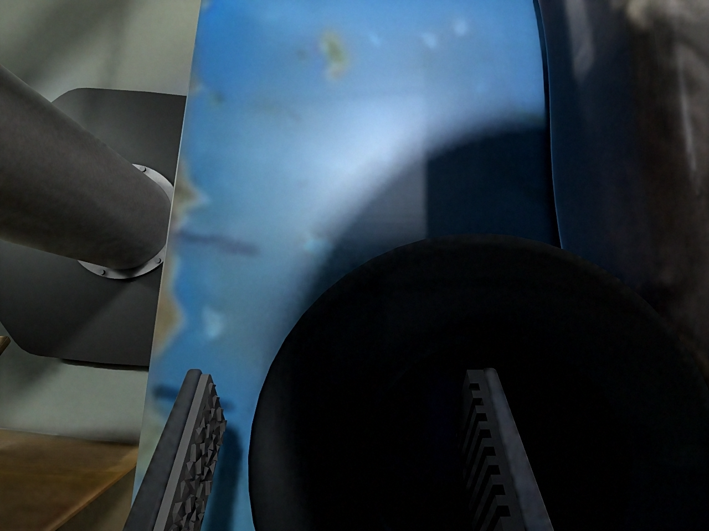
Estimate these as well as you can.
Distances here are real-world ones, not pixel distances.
- The spot at pixel (561, 473) is how far from the spot at pixel (194, 236)?
- 161 millimetres.
- The spot at pixel (587, 155) is how far from the spot at pixel (5, 500)?
- 676 millimetres.
- The spot at pixel (367, 98) is how far from the spot at pixel (122, 420)?
- 855 millimetres.
- Is the spot at pixel (561, 473) more remote from the camera than the spot at pixel (194, 236)? Return a boolean.
- False
- what depth is the spot at pixel (5, 500) at
- 532 millimetres.
